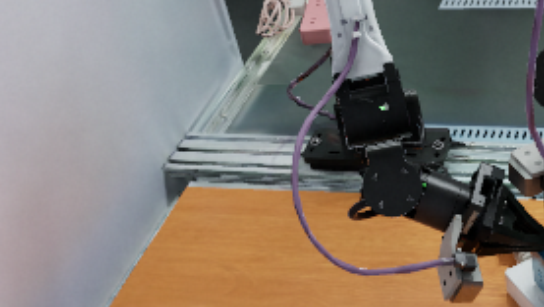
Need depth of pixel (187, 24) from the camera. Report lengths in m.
1.5
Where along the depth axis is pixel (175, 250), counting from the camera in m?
1.3
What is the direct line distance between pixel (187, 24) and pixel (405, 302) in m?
0.6
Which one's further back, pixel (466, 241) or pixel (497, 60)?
pixel (497, 60)
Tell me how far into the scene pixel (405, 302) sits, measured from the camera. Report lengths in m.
1.1
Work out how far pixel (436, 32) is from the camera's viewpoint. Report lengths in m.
1.6
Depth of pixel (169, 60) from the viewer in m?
1.5
